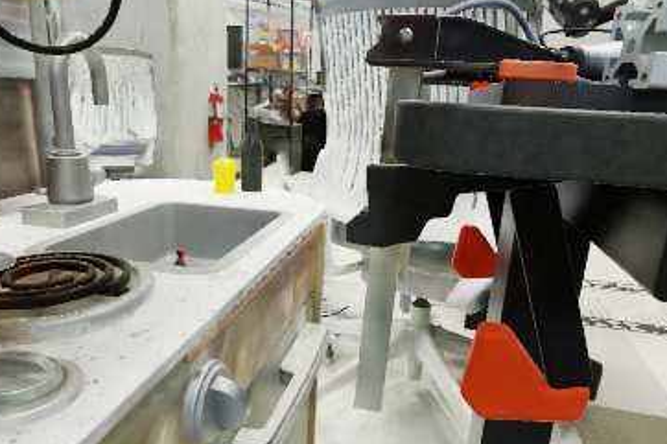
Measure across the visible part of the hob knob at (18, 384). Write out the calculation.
Physical size ≈ 2.4 cm
Edges: (18, 350), (18, 403)
Size in pixels = 403 - 350 = 53 px
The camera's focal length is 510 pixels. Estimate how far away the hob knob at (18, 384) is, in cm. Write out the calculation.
Distance = focal length * physical size / size in pixels = 510 * 2.4 / 53 = 23.1 cm
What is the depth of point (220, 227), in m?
0.647
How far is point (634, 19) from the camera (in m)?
0.252
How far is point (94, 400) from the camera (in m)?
0.236
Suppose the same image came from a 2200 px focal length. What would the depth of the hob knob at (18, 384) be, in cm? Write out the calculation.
Distance = focal length * physical size / size in pixels = 2200 * 2.4 / 53 = 99.6 cm
